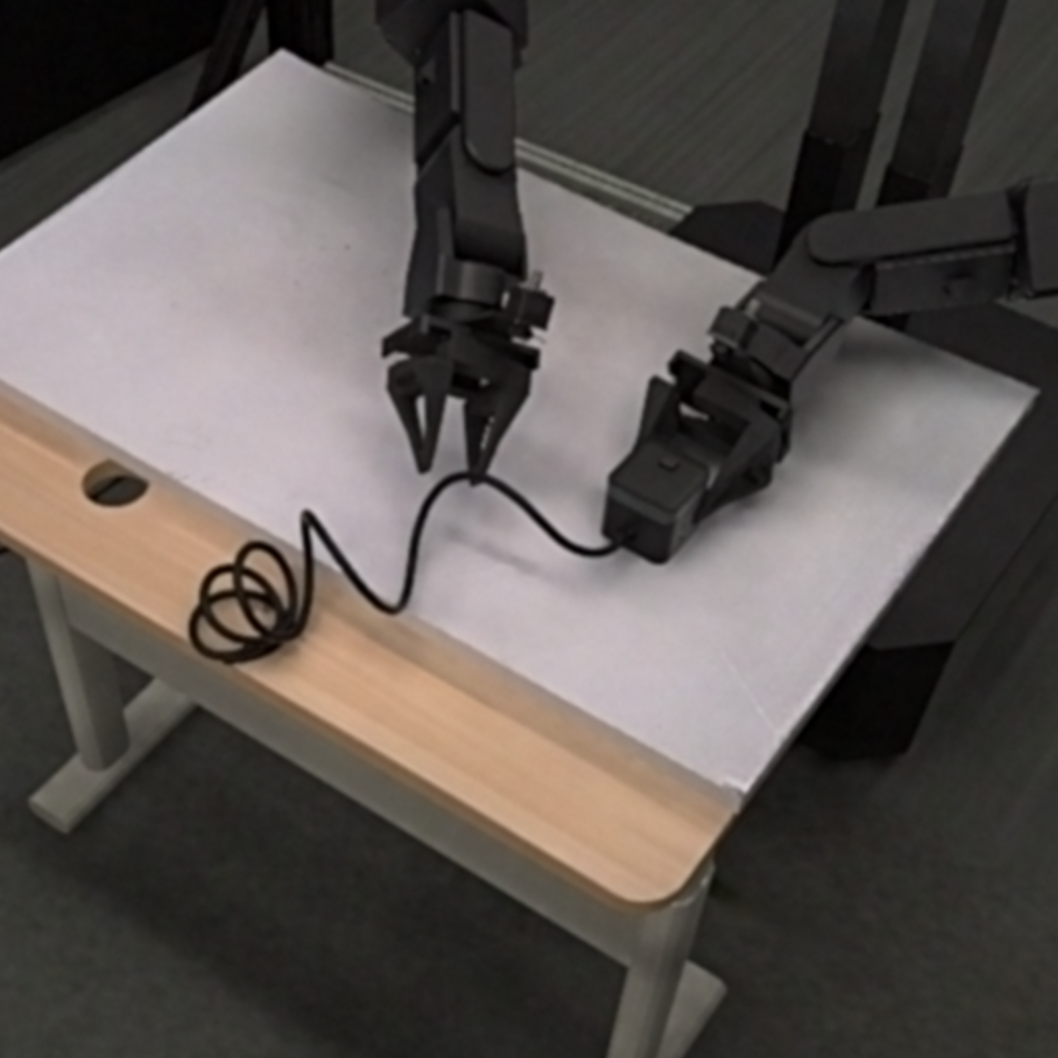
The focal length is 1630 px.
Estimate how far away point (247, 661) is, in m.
1.168
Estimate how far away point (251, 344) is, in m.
1.341
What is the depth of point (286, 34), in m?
2.620
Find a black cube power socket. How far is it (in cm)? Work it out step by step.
Location: (634, 491)
Edge pixels: (629, 550), (678, 451)
Size in the image = √((678 − 629)² + (550 − 451)²) = 110 px
Actual size ≈ 8.0 cm
Depth = focal length × actual size / size in the image = 1630 × 8.0 / 110 = 118.5 cm
